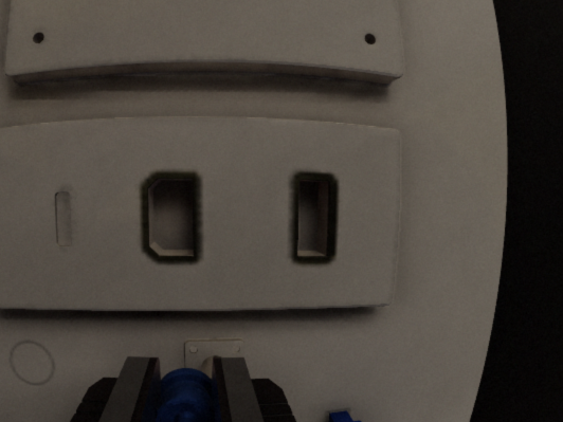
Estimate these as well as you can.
### Check which of pixel 139,255 and pixel 473,205 is farther from the camera. Reply in plain English.
Of the pair pixel 139,255 and pixel 473,205, the one farther out is pixel 473,205.

### Check which of pixel 507,205 and the small blue peg at 188,399 is farther from the camera. Reply in plain English.
Of the pair pixel 507,205 and the small blue peg at 188,399, the one farther out is pixel 507,205.

### Check which of pixel 473,374 and pixel 76,203 is farther from the camera. Reply in plain English.
Of the pair pixel 473,374 and pixel 76,203, the one farther out is pixel 473,374.

### Check which of pixel 106,318 and pixel 562,375 is farther from the camera. Reply in plain English.
Of the pair pixel 106,318 and pixel 562,375, the one farther out is pixel 562,375.

